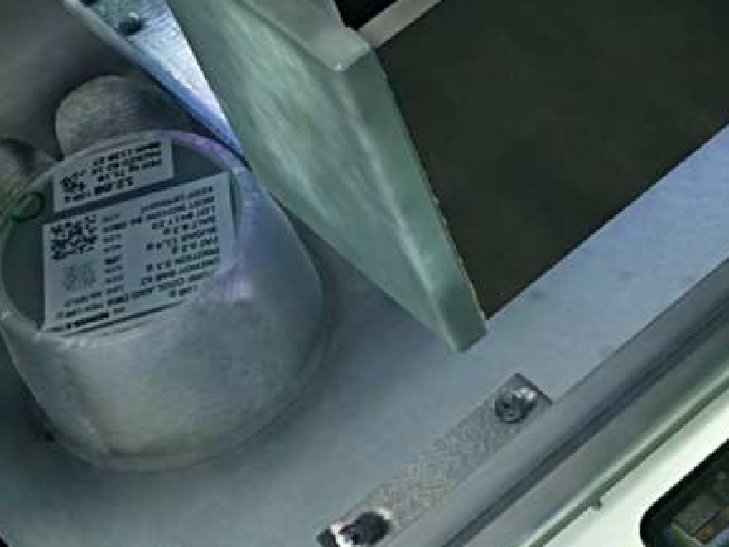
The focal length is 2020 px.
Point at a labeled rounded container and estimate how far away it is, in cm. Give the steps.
Position in the image: (181, 272)
Opposite edges: (85, 149), (235, 448)
Apparent span = √((235 − 85)² + (448 − 149)²) = 335 px
Real span ≈ 12.5 cm
Depth = focal length × real span ÷ apparent span = 2020 × 12.5 ÷ 335 = 75.4 cm
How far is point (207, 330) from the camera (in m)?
0.699
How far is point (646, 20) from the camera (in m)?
0.364
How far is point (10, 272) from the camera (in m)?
0.718
